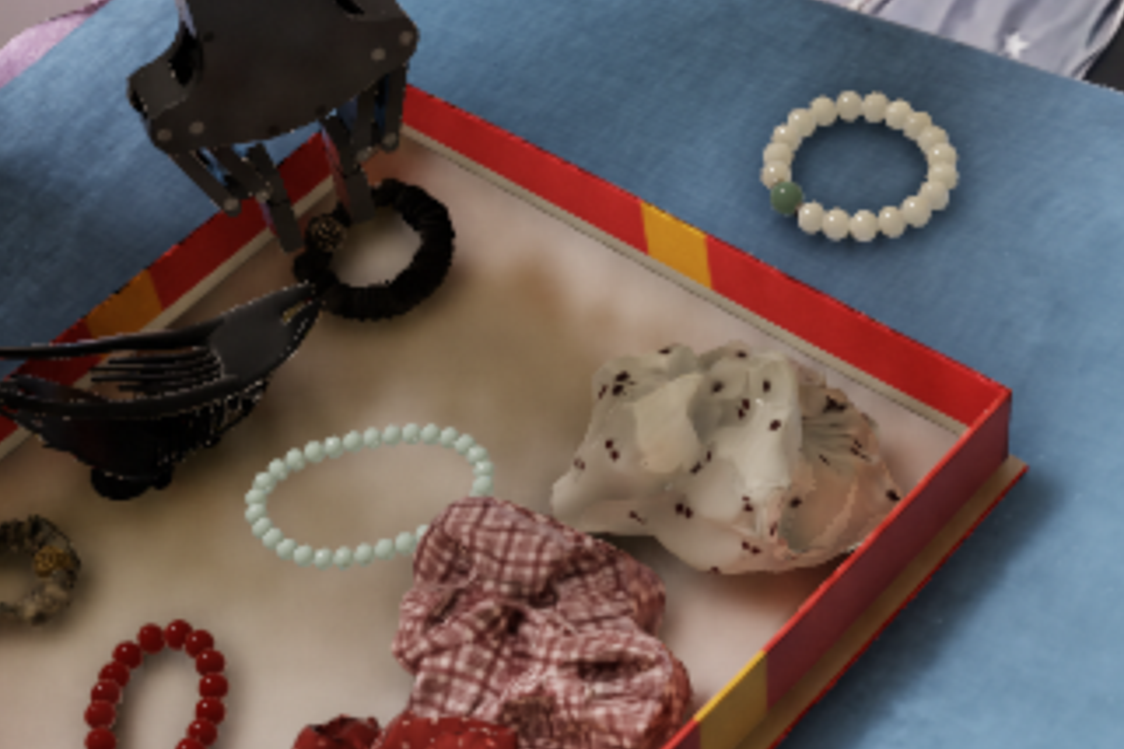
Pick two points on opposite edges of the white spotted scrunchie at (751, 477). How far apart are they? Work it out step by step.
Physical span ≈ 6.6 cm
Edge pixels: (702, 570), (774, 350)
Apparent span = √((774 − 702)² + (570 − 350)²) = 231 px
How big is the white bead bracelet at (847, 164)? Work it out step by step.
Physical span ≈ 6.6 cm
Edge pixels: (763, 155), (958, 177)
Apparent span = √((958 − 763)² + (177 − 155)²) = 196 px
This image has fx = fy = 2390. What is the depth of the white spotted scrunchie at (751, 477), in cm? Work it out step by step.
Distance = focal length × physical span ÷ apparent span = 2390 × 6.6 ÷ 231 = 68.3 cm
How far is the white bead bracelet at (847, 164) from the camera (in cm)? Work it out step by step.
Distance = focal length × physical span ÷ apparent span = 2390 × 6.6 ÷ 196 = 80.5 cm
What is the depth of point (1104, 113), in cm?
81.2
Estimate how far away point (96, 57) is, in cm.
90.9
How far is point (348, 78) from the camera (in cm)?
73.5
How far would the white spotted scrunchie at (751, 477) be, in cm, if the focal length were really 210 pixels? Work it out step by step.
Distance = focal length × physical span ÷ apparent span = 210 × 6.6 ÷ 231 = 6.0 cm
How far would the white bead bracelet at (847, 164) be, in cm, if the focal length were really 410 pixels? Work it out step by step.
Distance = focal length × physical span ÷ apparent span = 410 × 6.6 ÷ 196 = 13.8 cm
